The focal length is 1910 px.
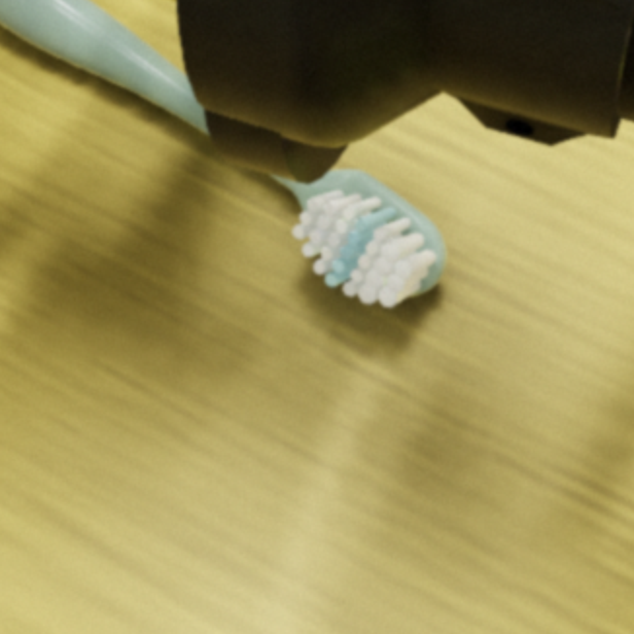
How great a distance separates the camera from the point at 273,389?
0.991 ft

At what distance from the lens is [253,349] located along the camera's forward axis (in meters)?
0.305

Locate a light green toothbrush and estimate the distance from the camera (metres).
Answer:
[366, 246], 0.292 metres

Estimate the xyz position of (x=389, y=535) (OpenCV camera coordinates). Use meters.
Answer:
(0.011, 0.033, 0.293)

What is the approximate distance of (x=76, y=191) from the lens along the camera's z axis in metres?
0.316

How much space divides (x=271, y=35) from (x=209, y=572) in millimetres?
149

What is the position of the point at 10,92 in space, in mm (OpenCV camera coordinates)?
(-52, -38, 323)

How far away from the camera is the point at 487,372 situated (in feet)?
0.994

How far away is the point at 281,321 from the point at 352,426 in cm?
2.1

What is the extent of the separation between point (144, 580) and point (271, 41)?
0.491 ft

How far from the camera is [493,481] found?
11.67 inches

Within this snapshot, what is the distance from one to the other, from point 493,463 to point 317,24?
0.153 meters

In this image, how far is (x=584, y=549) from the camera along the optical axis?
0.292 m

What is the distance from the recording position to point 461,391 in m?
0.302

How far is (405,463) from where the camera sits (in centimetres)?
29.7

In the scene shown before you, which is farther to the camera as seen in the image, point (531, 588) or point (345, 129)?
point (531, 588)

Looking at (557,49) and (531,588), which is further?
(531,588)

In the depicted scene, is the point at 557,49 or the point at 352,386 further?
the point at 352,386
